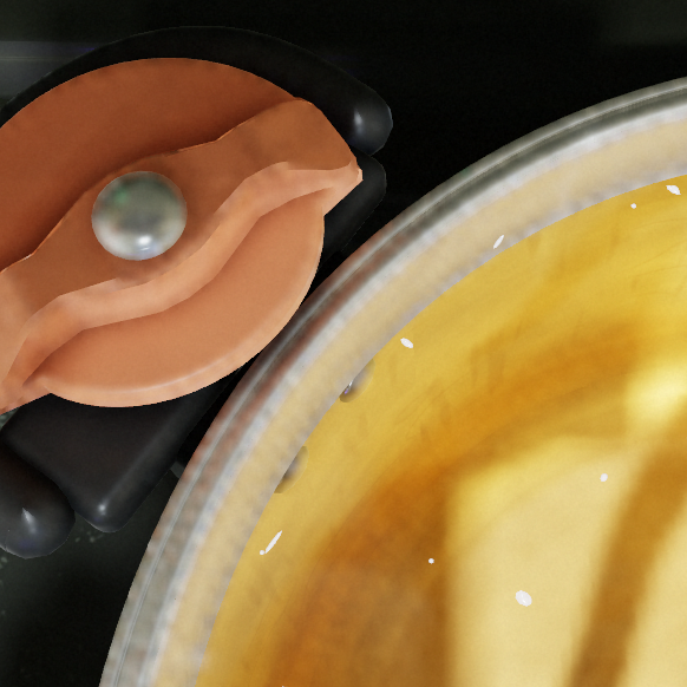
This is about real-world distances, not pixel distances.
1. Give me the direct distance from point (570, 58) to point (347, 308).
177 millimetres
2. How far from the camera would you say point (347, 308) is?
184 millimetres
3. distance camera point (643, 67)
335 millimetres
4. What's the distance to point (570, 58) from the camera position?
335 millimetres
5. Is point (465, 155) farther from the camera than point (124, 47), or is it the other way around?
point (465, 155)
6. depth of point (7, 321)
169 millimetres
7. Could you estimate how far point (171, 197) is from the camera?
169 millimetres
